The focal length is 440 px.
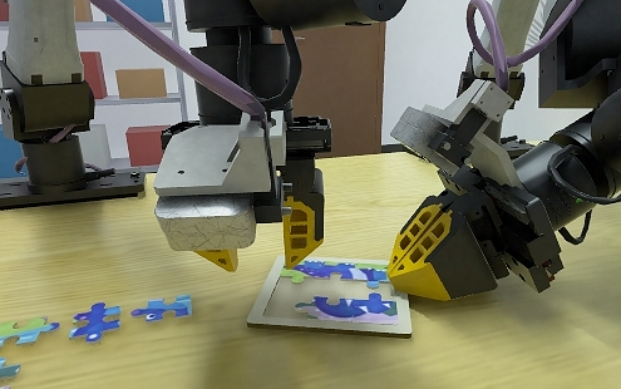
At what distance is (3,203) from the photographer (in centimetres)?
50.6

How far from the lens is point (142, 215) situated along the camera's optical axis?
19.25 inches

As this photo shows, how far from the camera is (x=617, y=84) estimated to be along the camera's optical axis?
262 mm

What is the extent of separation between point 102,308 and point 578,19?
1.247 ft

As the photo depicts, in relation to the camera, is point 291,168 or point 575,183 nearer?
point 291,168

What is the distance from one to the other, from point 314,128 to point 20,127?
40.3 centimetres

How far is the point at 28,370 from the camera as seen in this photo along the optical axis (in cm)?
24.5

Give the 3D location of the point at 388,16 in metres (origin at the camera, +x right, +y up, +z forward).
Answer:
(0.034, 0.078, 0.197)

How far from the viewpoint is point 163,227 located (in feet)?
0.63

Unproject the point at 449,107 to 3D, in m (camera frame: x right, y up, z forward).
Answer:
(0.086, 0.054, 0.272)

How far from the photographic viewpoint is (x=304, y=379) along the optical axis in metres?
0.23

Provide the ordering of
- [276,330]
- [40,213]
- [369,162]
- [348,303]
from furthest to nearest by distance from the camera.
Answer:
[369,162] > [40,213] > [348,303] > [276,330]

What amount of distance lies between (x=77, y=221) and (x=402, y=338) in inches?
14.87

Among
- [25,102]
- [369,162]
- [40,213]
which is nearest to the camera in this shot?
[25,102]

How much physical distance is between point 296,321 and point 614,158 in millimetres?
215

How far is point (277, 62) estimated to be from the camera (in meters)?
0.25

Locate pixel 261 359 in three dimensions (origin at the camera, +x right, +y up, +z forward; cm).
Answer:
(-2.9, -9.7, 25.1)

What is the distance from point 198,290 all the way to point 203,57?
17.3cm

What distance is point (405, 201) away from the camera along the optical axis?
1.703ft

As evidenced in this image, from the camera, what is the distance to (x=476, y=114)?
0.844 feet

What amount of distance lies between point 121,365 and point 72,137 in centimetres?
38.3

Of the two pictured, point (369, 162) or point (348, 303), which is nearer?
point (348, 303)

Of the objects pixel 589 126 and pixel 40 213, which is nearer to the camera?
pixel 589 126
